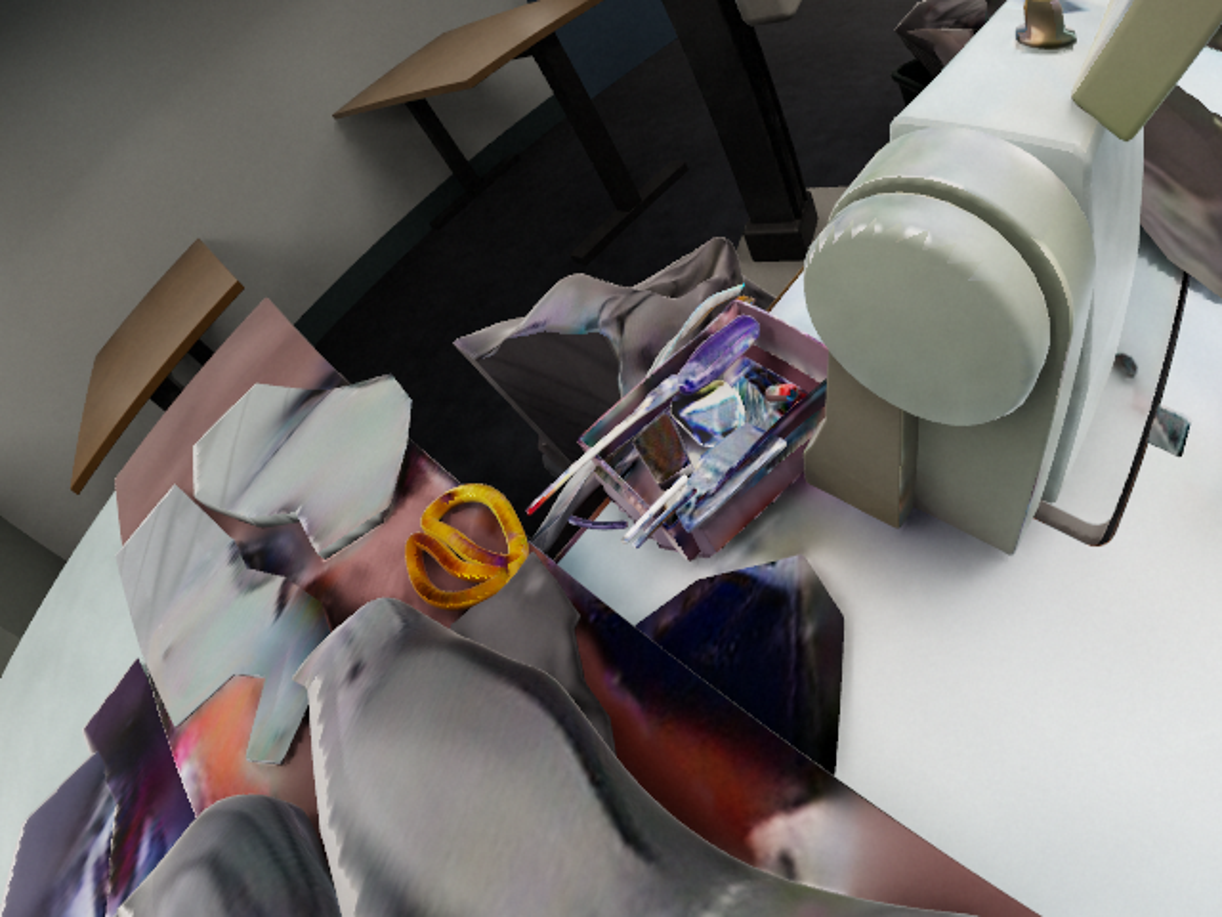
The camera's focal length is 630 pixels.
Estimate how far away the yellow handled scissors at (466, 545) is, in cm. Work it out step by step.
Actual span ≈ 8.4 cm
Opposite edges: (418, 594), (509, 502)
Span in pixels = √((509 − 418)² + (594 − 502)²) = 129 px
Depth = focal length × actual span / span in pixels = 630 × 8.4 / 129 = 41.0 cm
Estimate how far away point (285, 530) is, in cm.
52.0
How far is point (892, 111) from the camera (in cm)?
180.7
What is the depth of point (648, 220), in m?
1.970
